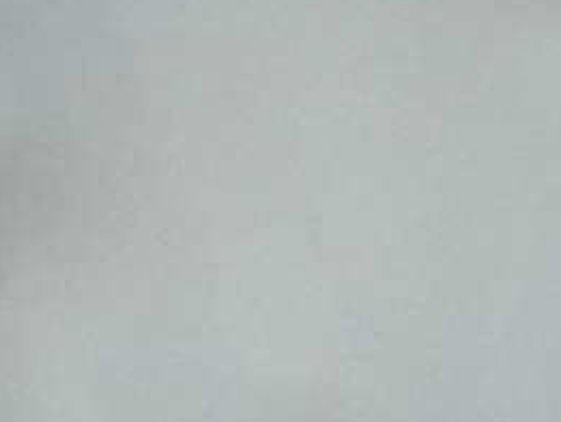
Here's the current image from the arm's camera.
Input: What's the distance between the spot at (153, 287) and the spot at (362, 412) in meters? Digits only.
Output: 0.079
Input: Farther one, the spot at (439, 48) or the spot at (362, 412)?
Output: spot at (439, 48)
Input: Tell me the distance from the viewpoint to the spot at (121, 334). [meters] Digits only.
Output: 0.267
Input: What's the z-distance of the spot at (218, 209) from the camera in meters? Digits only.
Output: 0.284
